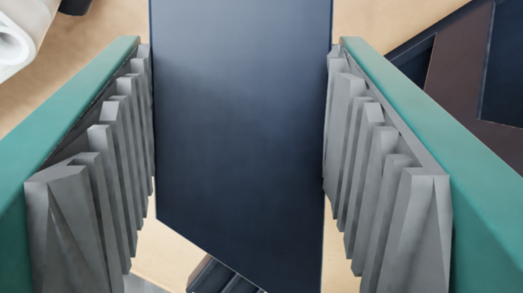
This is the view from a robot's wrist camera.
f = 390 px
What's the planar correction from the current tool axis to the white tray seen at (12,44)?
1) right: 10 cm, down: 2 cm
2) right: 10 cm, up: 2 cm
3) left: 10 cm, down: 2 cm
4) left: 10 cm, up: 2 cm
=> 3
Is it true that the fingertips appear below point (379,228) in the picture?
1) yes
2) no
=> 2
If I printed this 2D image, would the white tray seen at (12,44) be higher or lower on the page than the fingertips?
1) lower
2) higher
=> 2
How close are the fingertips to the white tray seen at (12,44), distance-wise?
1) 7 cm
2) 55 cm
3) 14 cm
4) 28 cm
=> 3
